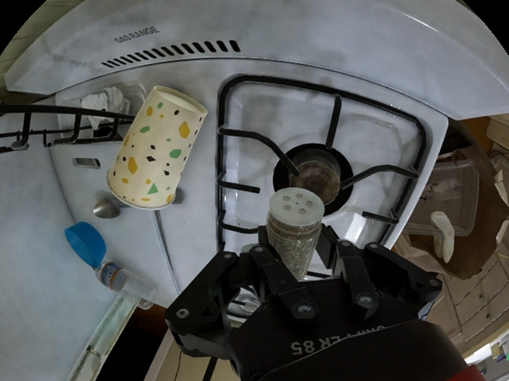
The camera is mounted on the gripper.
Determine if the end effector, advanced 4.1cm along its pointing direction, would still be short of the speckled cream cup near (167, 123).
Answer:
no
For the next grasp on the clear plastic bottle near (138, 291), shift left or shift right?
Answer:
left
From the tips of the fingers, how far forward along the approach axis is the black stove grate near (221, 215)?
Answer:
9.9cm
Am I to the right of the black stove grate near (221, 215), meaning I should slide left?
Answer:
yes
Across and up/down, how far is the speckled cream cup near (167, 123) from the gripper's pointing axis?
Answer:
left: 10.4cm, then up: 9.4cm
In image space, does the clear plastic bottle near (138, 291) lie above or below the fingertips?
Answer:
below
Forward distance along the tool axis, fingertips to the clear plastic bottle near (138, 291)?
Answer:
15.8cm
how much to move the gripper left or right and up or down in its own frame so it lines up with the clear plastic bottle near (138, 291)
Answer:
left: 28.0cm, then down: 21.4cm
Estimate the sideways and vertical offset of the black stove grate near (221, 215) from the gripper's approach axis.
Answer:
left: 7.1cm, then down: 1.8cm
